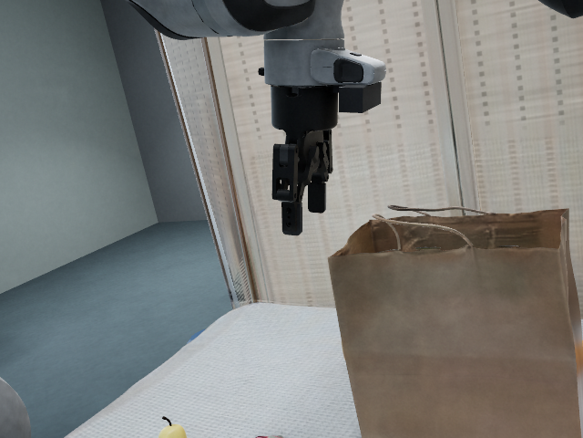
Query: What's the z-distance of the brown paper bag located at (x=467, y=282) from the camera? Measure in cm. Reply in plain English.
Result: Maybe 68.4 cm.
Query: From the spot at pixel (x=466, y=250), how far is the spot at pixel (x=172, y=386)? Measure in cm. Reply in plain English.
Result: It comes to 64.9 cm.
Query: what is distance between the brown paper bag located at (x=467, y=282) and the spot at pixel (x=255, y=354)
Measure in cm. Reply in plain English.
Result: Roughly 57.2 cm.
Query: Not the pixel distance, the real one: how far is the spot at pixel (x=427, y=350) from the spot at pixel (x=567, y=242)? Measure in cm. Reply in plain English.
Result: Roughly 22.1 cm.
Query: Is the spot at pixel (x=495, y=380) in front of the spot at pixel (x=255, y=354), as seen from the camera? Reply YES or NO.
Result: YES.
